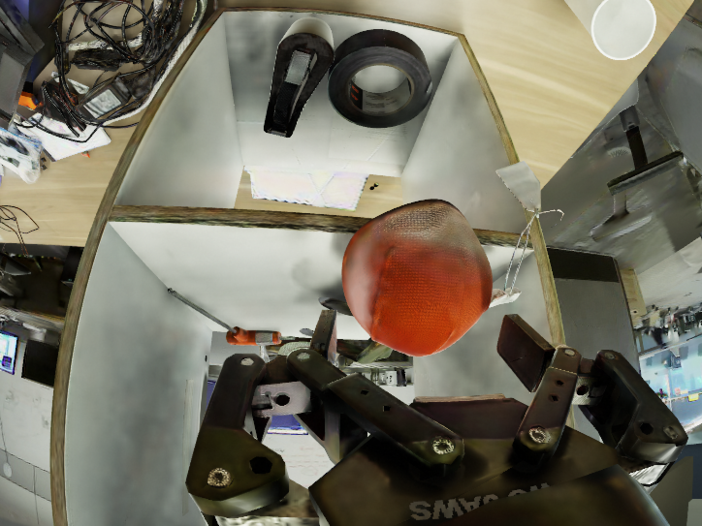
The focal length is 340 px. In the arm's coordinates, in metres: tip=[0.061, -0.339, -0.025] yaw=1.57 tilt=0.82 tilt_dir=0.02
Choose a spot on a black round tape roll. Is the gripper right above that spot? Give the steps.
Black round tape roll: pixel (380, 46)
Going straight down, the gripper lands at: (411, 224)
Offset right in the picture ≈ -0.007 m
Offset up in the picture ≈ -0.021 m (as if seen from straight overhead; perspective puts the point's pixel above the landing spot)
Picture right, in the arm's axes = (cos(yaw), sin(yaw)) = (cos(1.57), sin(1.57)) = (0.001, 1.000)
Picture up, in the arm's axes = (-sin(yaw), cos(yaw)) = (-1.000, 0.001)
Move = offset right * picture right + offset up * picture up = -0.007 * (0.001, 1.000) + (-0.021) * (-1.000, 0.001) = (0.021, -0.007) m
New position = tip + move = (0.061, -0.339) + (0.021, -0.007) = (0.082, -0.346) m
Distance to move = sqrt(0.021^2 + (-0.007)^2) = 0.022 m
Lined up (within 0.02 m)? 0.022 >= 0.02, so no
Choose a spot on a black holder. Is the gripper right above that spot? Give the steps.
Black holder: pixel (316, 31)
Going straight down, the gripper lands at: (411, 224)
Offset right in the picture ≈ -0.075 m
Offset up in the picture ≈ 0.001 m
Picture right, in the arm's axes = (cos(yaw), sin(yaw)) = (cos(1.57), sin(1.57)) = (0.001, 1.000)
Picture up, in the arm's axes = (-sin(yaw), cos(yaw)) = (-1.000, 0.001)
Move = offset right * picture right + offset up * picture up = -0.075 * (0.001, 1.000) + 0.001 * (-1.000, 0.001) = (-0.001, -0.075) m
New position = tip + move = (0.061, -0.339) + (-0.001, -0.075) = (0.060, -0.414) m
Distance to move = sqrt((-0.001)^2 + (-0.075)^2) = 0.075 m
Lined up (within 0.02 m)? 0.075 >= 0.02, so no
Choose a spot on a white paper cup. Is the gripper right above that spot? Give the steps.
White paper cup: pixel (627, 35)
Going straight down, the gripper lands at: (411, 224)
Offset right in the picture ≈ 0.271 m
Offset up in the picture ≈ 0.072 m
Picture right, in the arm's axes = (cos(yaw), sin(yaw)) = (cos(1.57), sin(1.57)) = (0.001, 1.000)
Picture up, in the arm's axes = (-sin(yaw), cos(yaw)) = (-1.000, 0.001)
Move = offset right * picture right + offset up * picture up = 0.271 * (0.001, 1.000) + 0.072 * (-1.000, 0.001) = (-0.072, 0.271) m
New position = tip + move = (0.061, -0.339) + (-0.072, 0.271) = (-0.011, -0.068) m
Distance to move = sqrt((-0.072)^2 + 0.271^2) = 0.280 m
Lined up (within 0.02 m)? 0.280 >= 0.02, so no
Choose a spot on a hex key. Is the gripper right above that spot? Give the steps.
Hex key: pixel (249, 336)
Going straight down, the gripper lands at: (411, 224)
Offset right in the picture ≈ -0.163 m
Offset up in the picture ≈ -0.251 m
Picture right, in the arm's axes = (cos(yaw), sin(yaw)) = (cos(1.57), sin(1.57)) = (0.001, 1.000)
Picture up, in the arm's axes = (-sin(yaw), cos(yaw)) = (-1.000, 0.001)
Move = offset right * picture right + offset up * picture up = -0.163 * (0.001, 1.000) + (-0.251) * (-1.000, 0.001) = (0.251, -0.163) m
New position = tip + move = (0.061, -0.339) + (0.251, -0.163) = (0.312, -0.502) m
Distance to move = sqrt(0.251^2 + (-0.163)^2) = 0.299 m
Lined up (within 0.02 m)? 0.299 >= 0.02, so no
